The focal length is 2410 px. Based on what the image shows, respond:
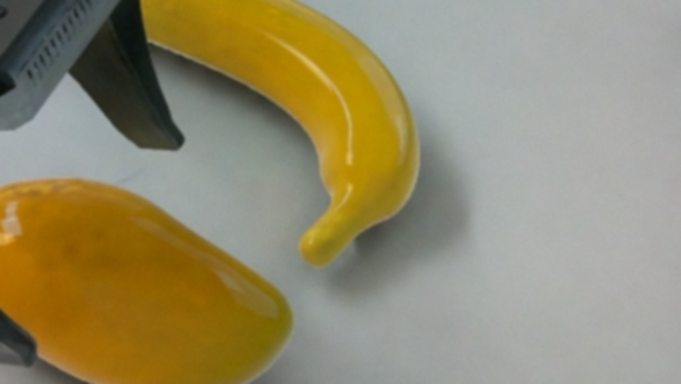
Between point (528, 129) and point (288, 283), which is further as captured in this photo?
point (528, 129)

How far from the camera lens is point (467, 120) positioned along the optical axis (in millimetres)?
953

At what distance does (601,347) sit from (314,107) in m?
0.141

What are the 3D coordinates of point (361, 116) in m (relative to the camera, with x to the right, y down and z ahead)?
(0.008, -0.028, 0.899)

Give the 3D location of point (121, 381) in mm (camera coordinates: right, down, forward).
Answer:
(-74, 64, 814)

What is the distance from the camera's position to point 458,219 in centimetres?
91.5

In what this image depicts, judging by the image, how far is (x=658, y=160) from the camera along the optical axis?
3.105 feet

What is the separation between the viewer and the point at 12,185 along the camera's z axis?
83.3cm

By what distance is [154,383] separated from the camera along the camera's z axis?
81.1 centimetres

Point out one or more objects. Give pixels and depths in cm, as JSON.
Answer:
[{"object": "yellow banana", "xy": [355, 93], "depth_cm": 90.6}]

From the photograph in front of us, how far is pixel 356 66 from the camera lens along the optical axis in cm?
91.5

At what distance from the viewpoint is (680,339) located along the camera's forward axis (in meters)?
0.882

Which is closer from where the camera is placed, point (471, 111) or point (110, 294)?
point (110, 294)

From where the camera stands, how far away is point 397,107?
2.970 feet

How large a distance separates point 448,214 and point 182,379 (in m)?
0.152

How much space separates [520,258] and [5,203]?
20.0cm

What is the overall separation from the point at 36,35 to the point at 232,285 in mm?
168
